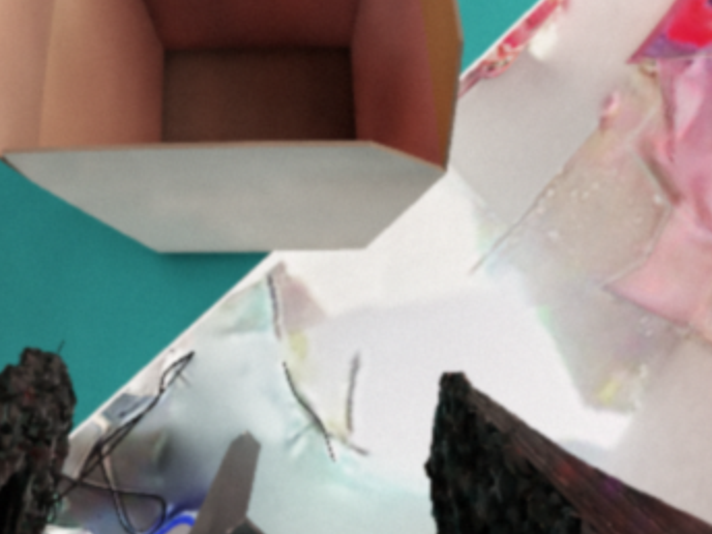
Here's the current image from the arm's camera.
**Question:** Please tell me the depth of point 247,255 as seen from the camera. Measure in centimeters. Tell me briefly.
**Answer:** The distance from the camera to point 247,255 is 42.3 cm.

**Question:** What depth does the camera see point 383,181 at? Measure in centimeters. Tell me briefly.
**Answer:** Looking through the camera, point 383,181 is about 21.5 cm away.

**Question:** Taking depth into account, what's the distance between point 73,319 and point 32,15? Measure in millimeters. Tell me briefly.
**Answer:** Point 32,15 lies at a distance from point 73,319 of about 280 mm.

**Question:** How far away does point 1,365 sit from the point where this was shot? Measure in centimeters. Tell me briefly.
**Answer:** The depth of point 1,365 is 39.3 cm.

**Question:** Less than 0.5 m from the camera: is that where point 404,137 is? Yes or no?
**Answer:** Yes

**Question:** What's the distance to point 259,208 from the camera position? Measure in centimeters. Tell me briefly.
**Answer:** The estimated depth of point 259,208 from the camera is 25.7 cm.

